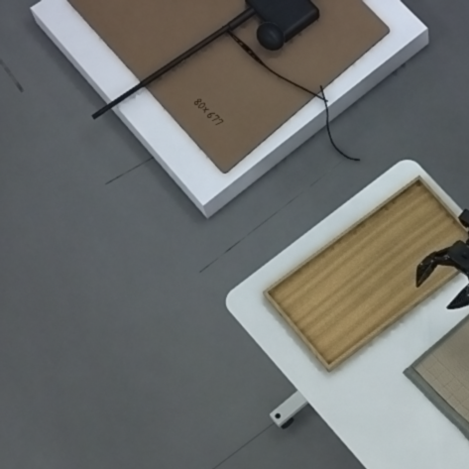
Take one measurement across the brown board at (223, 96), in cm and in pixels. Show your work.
True size: about 31.0 cm
Opposite edges: (184, 131), (261, 64)
Size in the image = sqrt((261 - 184)^2 + (131 - 64)^2) = 102 px
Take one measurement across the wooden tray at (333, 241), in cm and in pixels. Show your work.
True size: about 48.7 cm
Opposite edges: (264, 293), (421, 177)
Size in the image = sqrt((421 - 264)^2 + (293 - 177)^2) = 195 px
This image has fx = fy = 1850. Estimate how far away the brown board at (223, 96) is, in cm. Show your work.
Distance = focal length * true size / size in the image = 1850 * 31.0 / 102 = 562.3 cm
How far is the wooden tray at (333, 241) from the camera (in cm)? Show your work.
Distance = focal length * true size / size in the image = 1850 * 48.7 / 195 = 462.0 cm
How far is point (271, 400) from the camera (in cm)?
523.1
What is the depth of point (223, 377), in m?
5.26
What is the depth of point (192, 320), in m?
5.33
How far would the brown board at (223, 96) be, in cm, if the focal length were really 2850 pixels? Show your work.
Distance = focal length * true size / size in the image = 2850 * 31.0 / 102 = 866.2 cm
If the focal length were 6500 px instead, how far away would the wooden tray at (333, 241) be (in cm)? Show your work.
Distance = focal length * true size / size in the image = 6500 * 48.7 / 195 = 1623.3 cm
